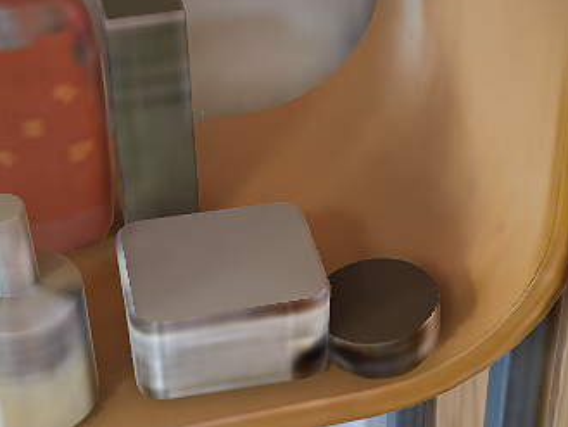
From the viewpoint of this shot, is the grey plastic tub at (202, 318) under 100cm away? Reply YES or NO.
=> YES
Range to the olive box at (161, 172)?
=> The estimated depth of the olive box at (161, 172) from the camera is 68.4cm.
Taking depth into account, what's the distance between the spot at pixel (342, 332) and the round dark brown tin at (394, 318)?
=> Taking depth into account, the spot at pixel (342, 332) and the round dark brown tin at (394, 318) are 2.5cm apart.
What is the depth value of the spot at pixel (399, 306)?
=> The camera is separated from the spot at pixel (399, 306) by 62.0cm.
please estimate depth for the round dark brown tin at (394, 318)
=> The estimated depth of the round dark brown tin at (394, 318) from the camera is 61.4cm.
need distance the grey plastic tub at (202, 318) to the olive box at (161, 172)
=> The direct distance between the grey plastic tub at (202, 318) and the olive box at (161, 172) works out to 12.6cm.
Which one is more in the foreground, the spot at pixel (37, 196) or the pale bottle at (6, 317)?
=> Out of the spot at pixel (37, 196) and the pale bottle at (6, 317), closest to the camera is the pale bottle at (6, 317).
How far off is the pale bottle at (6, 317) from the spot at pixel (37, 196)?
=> A string stretched from the spot at pixel (37, 196) to the pale bottle at (6, 317) would measure 12.9cm.
